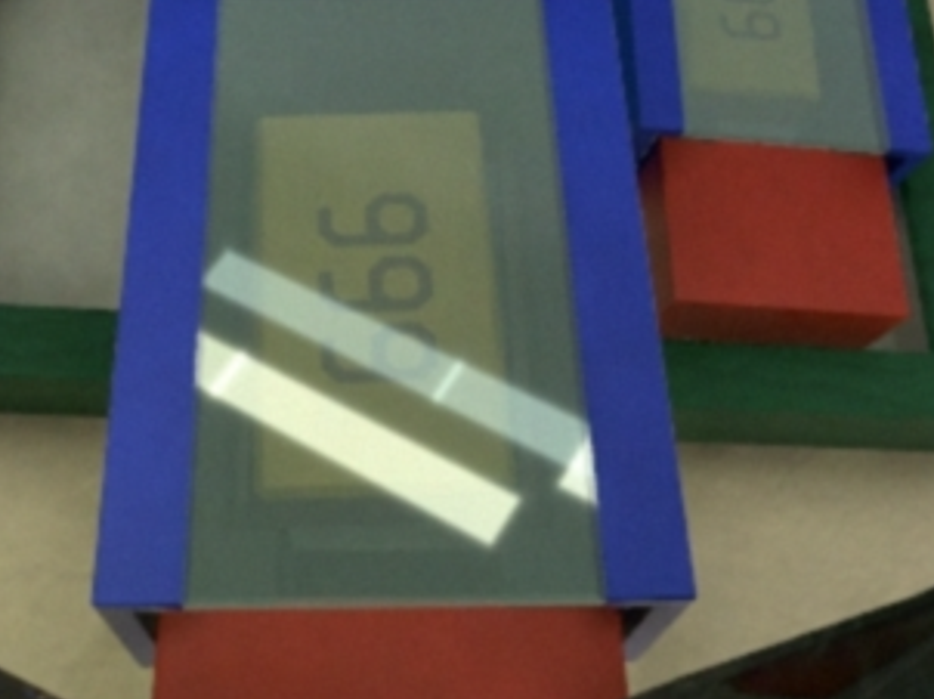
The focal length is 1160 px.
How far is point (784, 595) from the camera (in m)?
0.178
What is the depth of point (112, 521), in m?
0.090
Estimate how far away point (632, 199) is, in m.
0.104
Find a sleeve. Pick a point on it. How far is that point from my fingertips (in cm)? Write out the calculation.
Where the fingertips would meet: at (390, 681), depth ~ 8.9 cm
Sleeve: at (434, 378), depth ~ 9.6 cm
Ahead = object depth - fingertip depth = 9.6 - 8.9 = 0.7 cm
Right of the fingertips ~ 0.4 cm
Down from the fingertips ~ -2.3 cm
Straight-line distance = sqrt(ahead**2 + right**2 + down**2) = sqrt(0.7**2 + 0.4**2 + (-2.3)**2) = 2.4 cm
